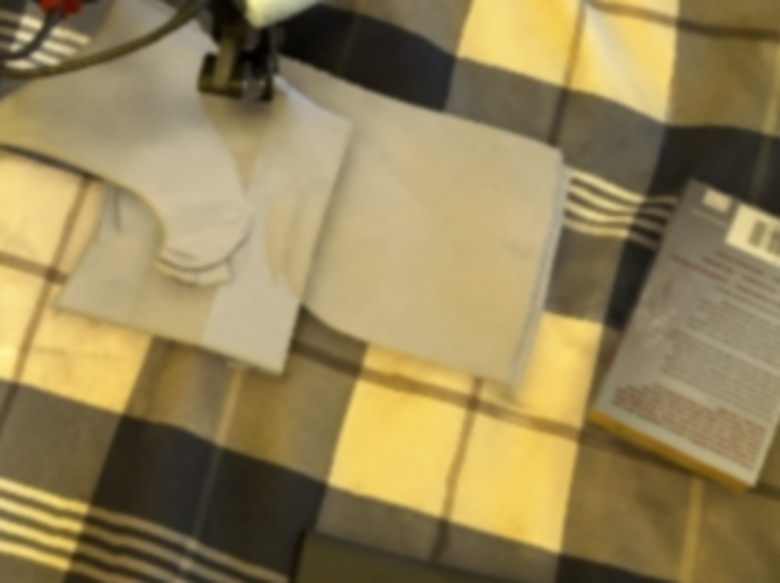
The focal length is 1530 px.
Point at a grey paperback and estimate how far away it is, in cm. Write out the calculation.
Location: (751, 340)
Opposite edges: (667, 456), (769, 213)
Size in the image = sqrt((769 - 667)**2 + (456 - 213)**2) = 264 px
Physical size ~ 17.4 cm
Distance = focal length * physical size / size in the image = 1530 * 17.4 / 264 = 100.8 cm
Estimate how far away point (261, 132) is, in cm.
99.0
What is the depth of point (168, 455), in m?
0.95
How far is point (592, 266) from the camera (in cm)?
100.3
